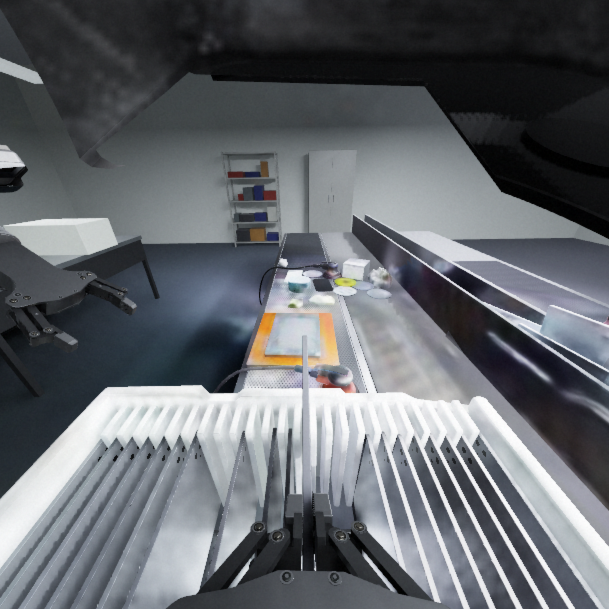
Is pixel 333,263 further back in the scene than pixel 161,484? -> Yep.
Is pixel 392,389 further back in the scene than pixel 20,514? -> Yep.
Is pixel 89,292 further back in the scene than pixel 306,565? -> Yep.
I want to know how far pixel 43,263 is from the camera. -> 28.4 centimetres.
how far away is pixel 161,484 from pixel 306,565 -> 26.9 centimetres.
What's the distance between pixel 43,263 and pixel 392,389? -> 75.9 centimetres.
